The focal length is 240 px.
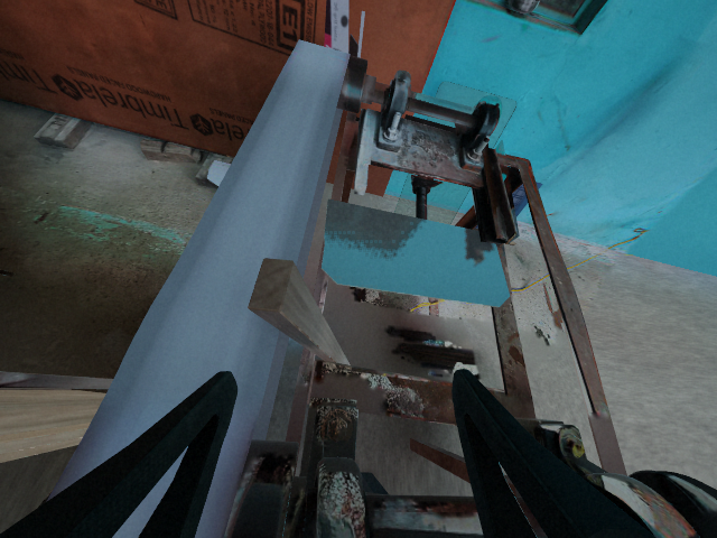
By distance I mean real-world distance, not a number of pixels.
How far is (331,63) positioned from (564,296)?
2.076 feet

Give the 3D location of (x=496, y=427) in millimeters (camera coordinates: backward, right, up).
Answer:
(-70, 41, -47)

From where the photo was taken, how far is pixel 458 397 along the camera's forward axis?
3.75 inches

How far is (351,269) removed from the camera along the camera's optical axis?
0.401m

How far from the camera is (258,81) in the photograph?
994mm

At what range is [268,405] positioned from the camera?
0.264m

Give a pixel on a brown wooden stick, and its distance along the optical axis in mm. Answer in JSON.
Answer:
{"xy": [277, 300], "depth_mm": 137}

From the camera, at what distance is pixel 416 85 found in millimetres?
939

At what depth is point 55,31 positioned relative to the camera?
3.075 feet

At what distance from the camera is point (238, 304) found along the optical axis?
0.214 meters

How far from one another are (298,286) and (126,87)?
5.293ft

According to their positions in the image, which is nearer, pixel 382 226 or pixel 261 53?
pixel 382 226

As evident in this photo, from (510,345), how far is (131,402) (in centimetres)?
49.9

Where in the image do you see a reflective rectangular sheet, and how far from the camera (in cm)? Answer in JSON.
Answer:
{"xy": [366, 248], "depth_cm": 42.8}

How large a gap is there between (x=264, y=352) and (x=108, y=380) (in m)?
0.839

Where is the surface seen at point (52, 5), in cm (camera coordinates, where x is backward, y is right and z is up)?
(-86.9, -112.8, 97.1)

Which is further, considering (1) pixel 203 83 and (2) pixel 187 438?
(1) pixel 203 83

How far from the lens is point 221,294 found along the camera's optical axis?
0.702ft

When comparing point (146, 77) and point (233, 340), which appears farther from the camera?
point (146, 77)
